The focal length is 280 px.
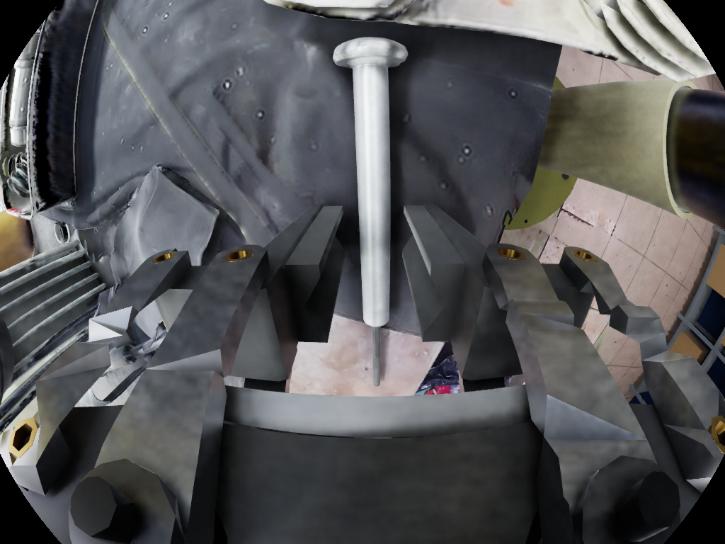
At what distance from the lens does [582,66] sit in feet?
2.497

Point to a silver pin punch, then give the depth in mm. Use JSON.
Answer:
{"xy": [377, 152], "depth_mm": 89}

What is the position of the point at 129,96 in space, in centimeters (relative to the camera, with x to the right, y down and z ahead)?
(-12.0, -9.0, 8.7)

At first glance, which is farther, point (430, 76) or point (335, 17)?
point (430, 76)

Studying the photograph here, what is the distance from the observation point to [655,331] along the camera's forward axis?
0.082 ft

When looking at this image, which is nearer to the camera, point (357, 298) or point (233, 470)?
point (233, 470)

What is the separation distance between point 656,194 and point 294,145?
34.4 cm

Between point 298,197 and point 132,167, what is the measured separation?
98 millimetres

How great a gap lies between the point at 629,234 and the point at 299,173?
1911 millimetres

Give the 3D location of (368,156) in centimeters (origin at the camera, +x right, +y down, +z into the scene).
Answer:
(0.2, -3.9, 9.0)

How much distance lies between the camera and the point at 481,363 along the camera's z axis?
0.053 m

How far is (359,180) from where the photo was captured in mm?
97

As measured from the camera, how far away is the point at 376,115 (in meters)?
0.082

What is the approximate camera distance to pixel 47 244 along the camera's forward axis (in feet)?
0.418

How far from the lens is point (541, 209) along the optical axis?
753 mm

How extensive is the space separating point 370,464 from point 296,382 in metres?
0.159

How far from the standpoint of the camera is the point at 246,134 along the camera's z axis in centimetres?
10.1
